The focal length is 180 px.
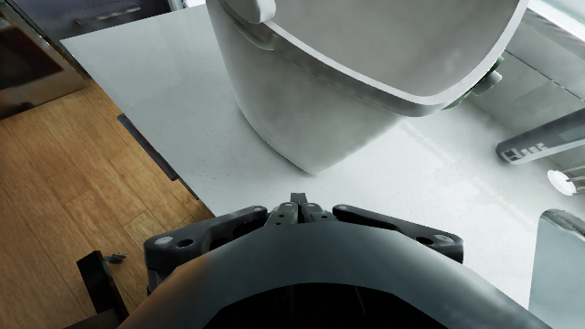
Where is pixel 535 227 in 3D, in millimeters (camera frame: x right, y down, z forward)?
(456, 118, 334)

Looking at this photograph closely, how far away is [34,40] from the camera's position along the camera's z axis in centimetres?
90.1

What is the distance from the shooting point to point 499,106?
17.19 inches

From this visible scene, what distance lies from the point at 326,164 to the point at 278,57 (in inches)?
5.37

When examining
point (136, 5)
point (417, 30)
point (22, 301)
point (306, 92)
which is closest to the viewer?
point (306, 92)

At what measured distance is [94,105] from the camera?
120.0 cm

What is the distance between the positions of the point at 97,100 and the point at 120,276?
115.1 cm

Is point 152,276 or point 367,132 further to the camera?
point 367,132

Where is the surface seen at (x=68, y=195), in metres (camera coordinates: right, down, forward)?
(-1.220, 0.166, 0.968)

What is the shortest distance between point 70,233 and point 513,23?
156.2cm

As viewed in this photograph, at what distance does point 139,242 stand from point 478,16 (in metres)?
1.366

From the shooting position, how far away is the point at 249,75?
0.179m

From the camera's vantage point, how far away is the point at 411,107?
4.01 inches

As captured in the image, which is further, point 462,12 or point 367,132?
point 462,12

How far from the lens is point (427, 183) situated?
327mm

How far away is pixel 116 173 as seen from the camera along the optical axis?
1058mm

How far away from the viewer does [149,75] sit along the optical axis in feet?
1.002
